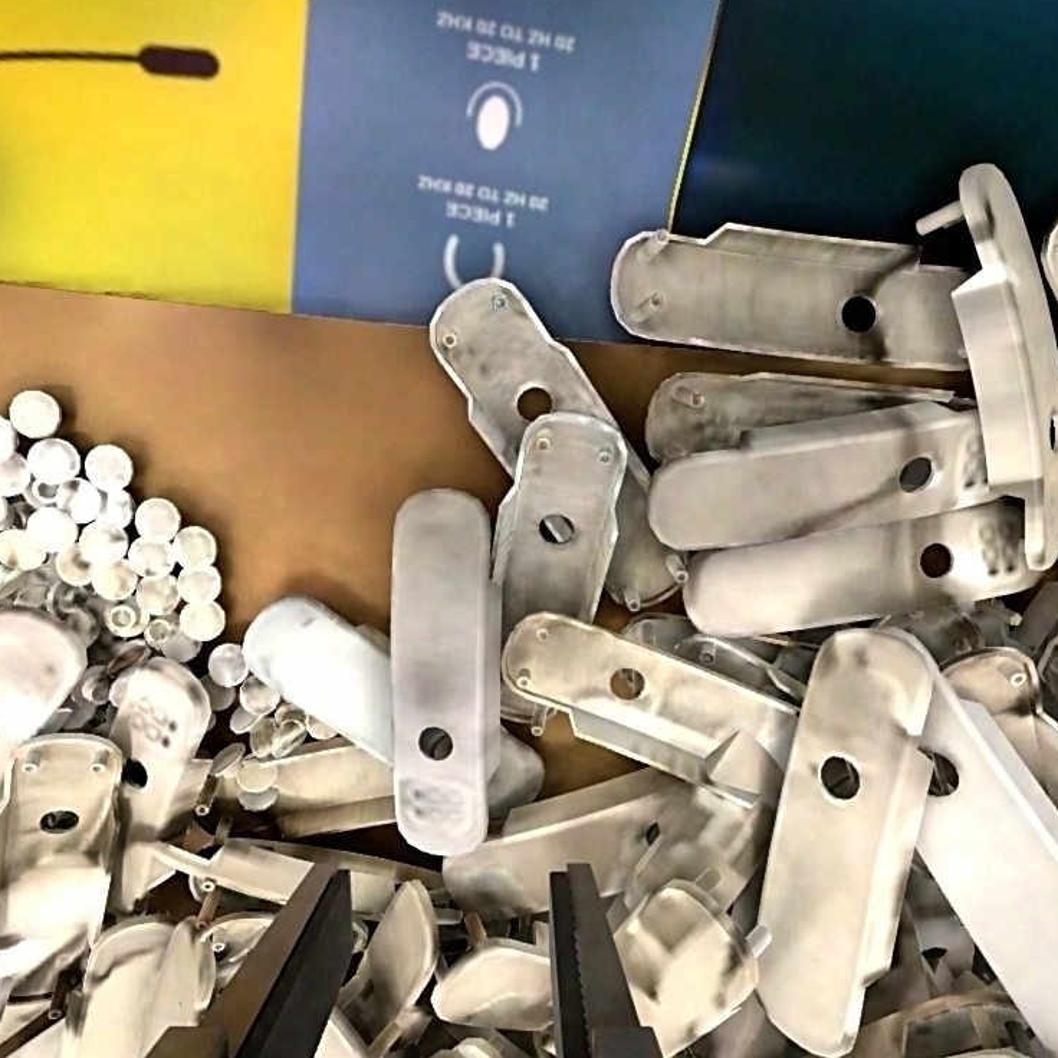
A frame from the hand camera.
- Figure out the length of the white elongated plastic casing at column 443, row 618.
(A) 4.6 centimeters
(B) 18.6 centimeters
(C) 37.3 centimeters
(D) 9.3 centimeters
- D
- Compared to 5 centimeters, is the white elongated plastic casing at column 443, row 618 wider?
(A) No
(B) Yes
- A
